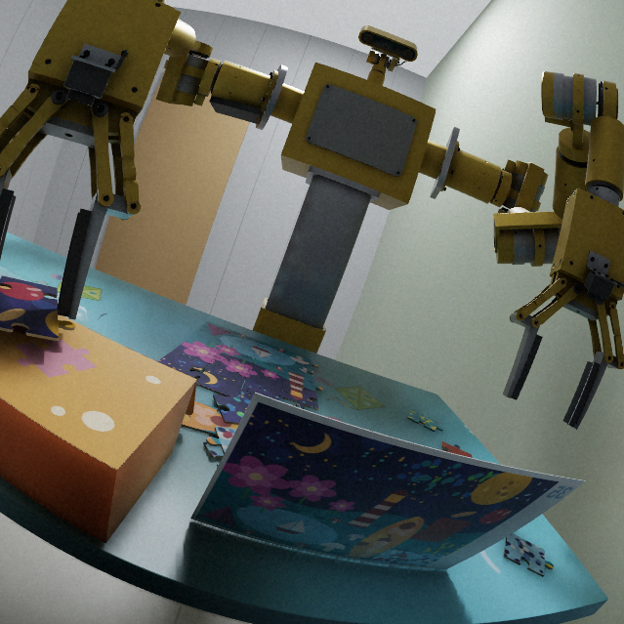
Q1. Depth to the picture card at (368, 510), please. Round it.
A1. ~0.15 m

Q2. Please estimate how far the picture card at (368, 510) lies from point (101, 290). Round it.
A2. ~0.50 m

Q3. Would point (547, 487) be farther from the viewpoint than point (343, 552)? Reply YES or NO.
A3. NO

Q4. Point (391, 556) or point (148, 578), farther from camera?
A4. point (391, 556)

Q5. If I'm looking through this camera, how far away is point (140, 569)? Round it.
A5. ~0.13 m

